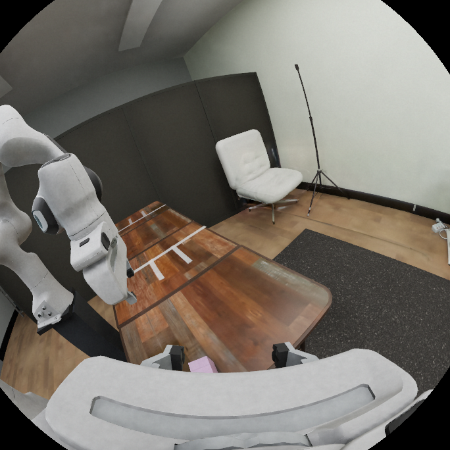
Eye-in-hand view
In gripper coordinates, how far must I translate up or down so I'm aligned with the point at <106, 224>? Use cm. Move the gripper 12 cm up.
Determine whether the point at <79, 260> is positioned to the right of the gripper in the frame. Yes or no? no
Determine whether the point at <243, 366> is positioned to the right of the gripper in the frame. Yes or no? yes
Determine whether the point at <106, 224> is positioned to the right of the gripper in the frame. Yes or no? no
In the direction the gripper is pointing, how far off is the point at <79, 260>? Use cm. Approx. 8 cm.
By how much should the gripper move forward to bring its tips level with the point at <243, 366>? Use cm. I'd say 24 cm.
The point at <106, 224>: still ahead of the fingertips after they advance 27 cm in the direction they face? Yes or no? no
